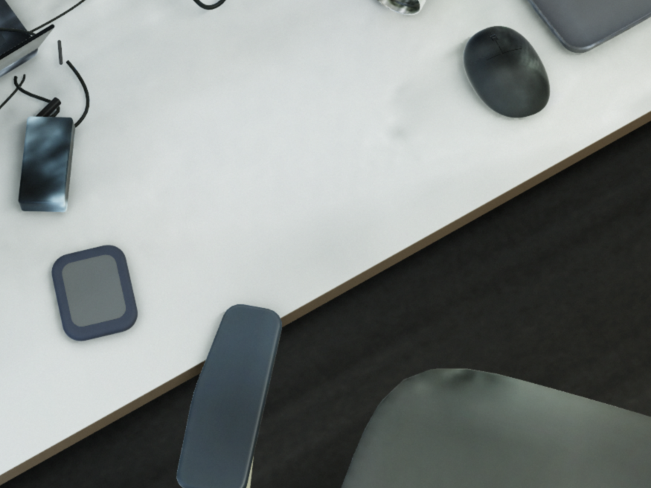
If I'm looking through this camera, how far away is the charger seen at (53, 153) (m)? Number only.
3.8
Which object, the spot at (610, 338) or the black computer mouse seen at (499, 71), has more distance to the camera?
spot at (610, 338)
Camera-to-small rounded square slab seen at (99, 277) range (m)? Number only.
3.8
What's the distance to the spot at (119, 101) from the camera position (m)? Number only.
3.9
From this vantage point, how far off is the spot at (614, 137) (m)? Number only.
3.8
